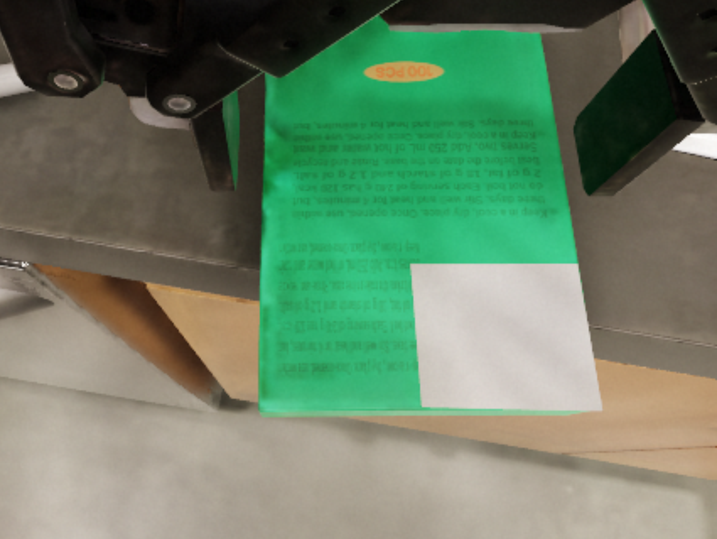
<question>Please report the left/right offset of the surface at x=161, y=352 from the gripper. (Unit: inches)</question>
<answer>Left 4.7 in</answer>
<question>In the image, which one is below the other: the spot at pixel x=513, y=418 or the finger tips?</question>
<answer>The spot at pixel x=513, y=418</answer>
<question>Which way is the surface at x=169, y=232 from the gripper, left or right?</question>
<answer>Left</answer>
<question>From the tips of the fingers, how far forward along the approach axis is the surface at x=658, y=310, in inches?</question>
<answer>0.9 in</answer>
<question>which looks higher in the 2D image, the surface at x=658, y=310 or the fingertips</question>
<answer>The fingertips</answer>
